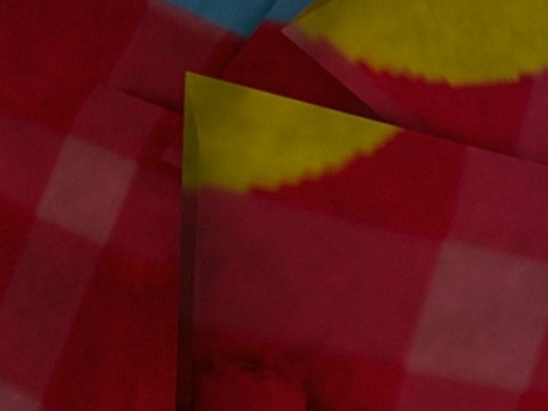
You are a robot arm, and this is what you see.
(1) Which lies at a shorter distance from the camera: the spot at pixel (x=223, y=292) or the spot at pixel (x=131, y=97)?
Solution: The spot at pixel (x=223, y=292).
(2) what depth is the spot at pixel (x=110, y=340) at
(Unit: cm)
Solution: 17.6 cm.
(3) Tell me the distance from the camera to the spot at pixel (x=523, y=190). (Unit: cm)
Solution: 11.8 cm.
(4) Report the depth value at the spot at pixel (x=104, y=235). (Unit: cm)
Solution: 18.0 cm.
(5) camera to the spot at pixel (x=230, y=47) distance pls
(Unit: cm)
Solution: 18.4 cm.
(6) distance from camera to the spot at pixel (x=203, y=57) (cm)?
Solution: 18.5 cm.
(7) Estimate the true distance between the spot at pixel (x=110, y=340) and the spot at pixel (x=131, y=97). (Unit: cm)
Solution: 3.8 cm.
